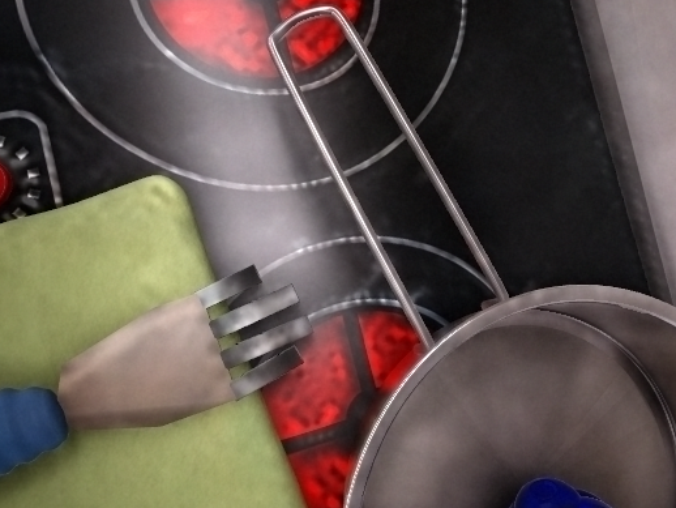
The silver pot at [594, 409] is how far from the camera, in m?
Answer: 0.127 m
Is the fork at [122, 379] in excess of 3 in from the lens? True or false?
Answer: True
